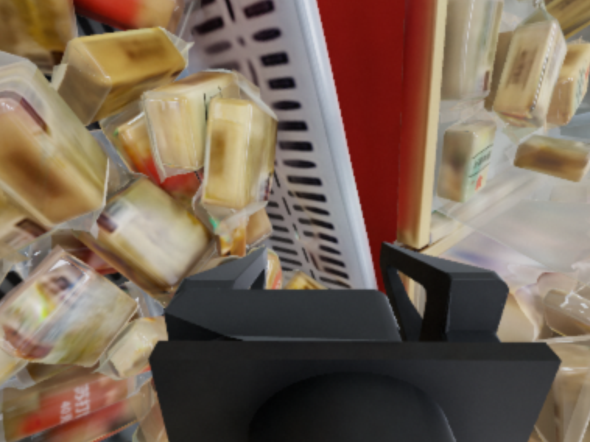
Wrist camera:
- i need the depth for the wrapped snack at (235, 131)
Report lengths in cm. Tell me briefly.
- About 19.5 cm from the camera.
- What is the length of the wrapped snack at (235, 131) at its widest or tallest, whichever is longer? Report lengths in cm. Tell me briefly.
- About 10.0 cm, I think.
